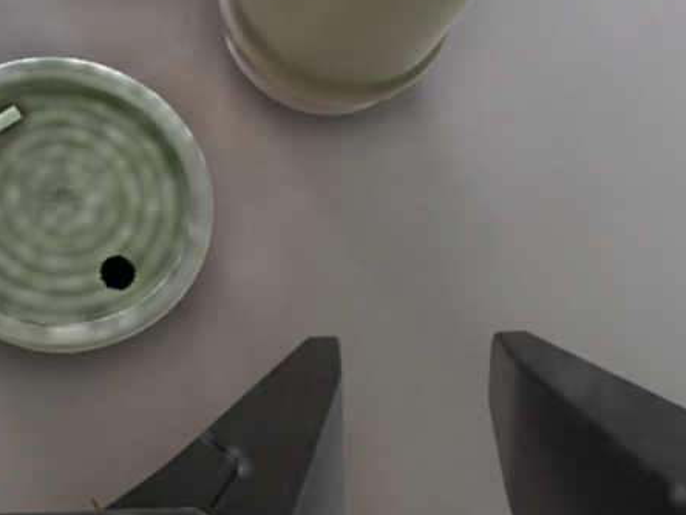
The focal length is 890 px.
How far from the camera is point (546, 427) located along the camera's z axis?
0.288 feet

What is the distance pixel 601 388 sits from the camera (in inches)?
3.40

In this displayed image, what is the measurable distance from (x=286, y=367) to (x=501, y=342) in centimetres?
2.6

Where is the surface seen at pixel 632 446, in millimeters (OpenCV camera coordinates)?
(24, 15, 72)

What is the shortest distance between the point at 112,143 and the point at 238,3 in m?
0.037

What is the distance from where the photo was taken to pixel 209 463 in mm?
70

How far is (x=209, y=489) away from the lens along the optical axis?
6.6 centimetres

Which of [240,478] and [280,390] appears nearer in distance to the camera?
[240,478]

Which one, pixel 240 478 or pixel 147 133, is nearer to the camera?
pixel 240 478

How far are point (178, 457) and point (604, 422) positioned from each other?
1.45 inches

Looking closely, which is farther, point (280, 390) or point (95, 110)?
point (95, 110)

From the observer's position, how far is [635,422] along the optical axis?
77mm

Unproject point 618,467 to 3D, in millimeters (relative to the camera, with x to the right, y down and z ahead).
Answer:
(22, 17, 72)

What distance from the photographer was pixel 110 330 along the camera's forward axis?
0.145 m

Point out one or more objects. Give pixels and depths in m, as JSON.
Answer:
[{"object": "light green round lid", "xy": [48, 252], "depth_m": 0.147}]

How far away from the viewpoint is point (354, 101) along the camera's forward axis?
17.6 centimetres

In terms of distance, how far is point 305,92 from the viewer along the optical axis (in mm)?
173
